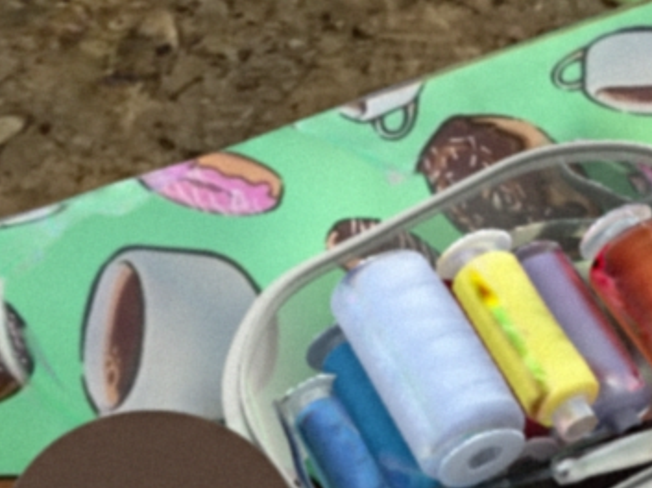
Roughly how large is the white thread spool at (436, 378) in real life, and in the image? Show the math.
True size ≈ 6.7 cm
Endpoints: (367, 258), (492, 474)
Size in pixels = √((492 − 367)² + (474 − 258)²) = 250 px
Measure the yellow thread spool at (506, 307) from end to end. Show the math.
True size ≈ 6.5 cm
Endpoints: (461, 238), (588, 432)
Size in pixels = √((588 − 461)² + (432 − 238)²) = 232 px
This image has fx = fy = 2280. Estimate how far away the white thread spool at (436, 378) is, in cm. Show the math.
Distance = focal length × true size / size in pixels = 2280 × 6.7 / 250 = 61.1 cm
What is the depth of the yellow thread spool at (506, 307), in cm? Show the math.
Distance = focal length × true size / size in pixels = 2280 × 6.5 / 232 = 63.9 cm
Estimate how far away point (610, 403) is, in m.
0.62
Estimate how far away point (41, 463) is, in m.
0.50
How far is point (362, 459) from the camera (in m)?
0.62
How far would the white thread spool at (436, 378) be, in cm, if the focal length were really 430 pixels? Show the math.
Distance = focal length × true size / size in pixels = 430 × 6.7 / 250 = 11.5 cm
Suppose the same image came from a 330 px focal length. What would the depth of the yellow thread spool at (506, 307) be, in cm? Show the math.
Distance = focal length × true size / size in pixels = 330 × 6.5 / 232 = 9.2 cm
